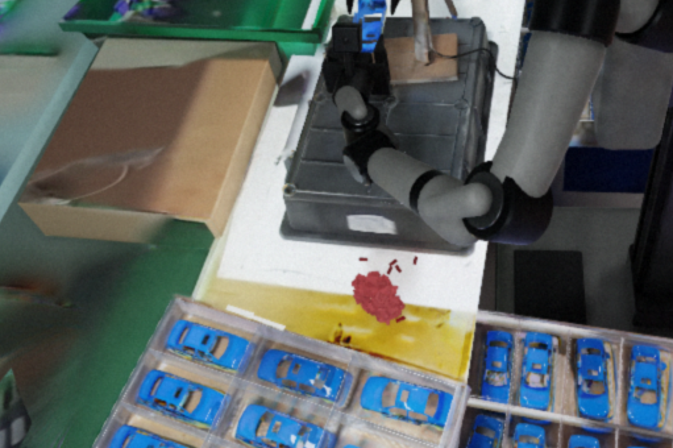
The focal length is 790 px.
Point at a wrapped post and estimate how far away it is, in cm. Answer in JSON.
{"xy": [402, 61], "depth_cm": 132.5}
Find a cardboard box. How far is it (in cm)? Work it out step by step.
Location: (196, 98)
Edge pixels: (111, 241), (190, 37)
Apparent size = √((190 − 111)² + (241 − 37)²) = 219 px
Actual size ≈ 41.7 cm
Distance from the camera = focal length × actual size / apparent size = 790 × 41.7 / 219 = 150.4 cm
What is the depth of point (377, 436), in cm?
104.3
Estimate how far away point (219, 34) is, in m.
1.501
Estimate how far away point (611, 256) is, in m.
1.753
